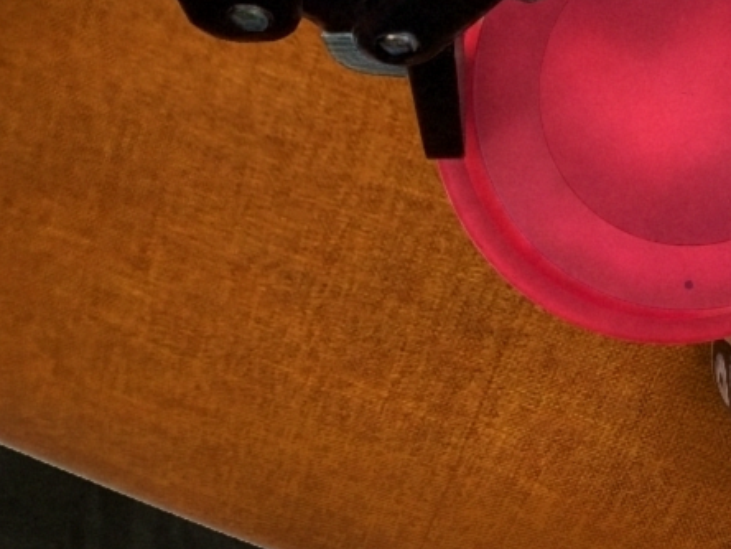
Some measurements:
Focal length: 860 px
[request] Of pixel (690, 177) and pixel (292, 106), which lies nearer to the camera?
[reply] pixel (690, 177)
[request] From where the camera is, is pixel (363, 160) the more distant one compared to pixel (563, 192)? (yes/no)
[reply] Yes
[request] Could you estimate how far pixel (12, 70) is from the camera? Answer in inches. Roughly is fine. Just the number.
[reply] 14
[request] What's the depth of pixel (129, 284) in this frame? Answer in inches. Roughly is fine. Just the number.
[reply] 14
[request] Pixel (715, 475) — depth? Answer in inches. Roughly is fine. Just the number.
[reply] 13
